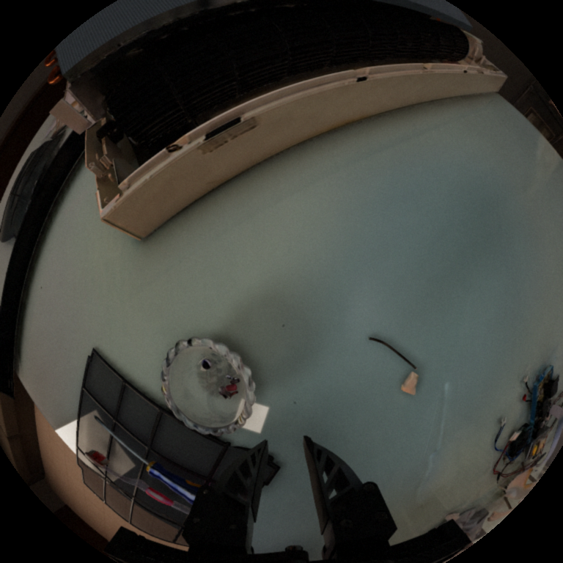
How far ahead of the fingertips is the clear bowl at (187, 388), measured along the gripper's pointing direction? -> Something like 0.064m.
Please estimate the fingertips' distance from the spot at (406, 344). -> The gap is 0.146m.
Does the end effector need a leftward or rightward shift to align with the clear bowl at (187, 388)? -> Hmm, left.
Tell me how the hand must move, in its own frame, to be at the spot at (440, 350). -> It's 0.166m right, 0.029m up and 0.066m forward in the gripper's frame.
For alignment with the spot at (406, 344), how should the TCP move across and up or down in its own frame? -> In gripper coordinates, pointing the fingers straight at the spot at (406, 344) calls for a shift of 0.121m right and 0.040m up.
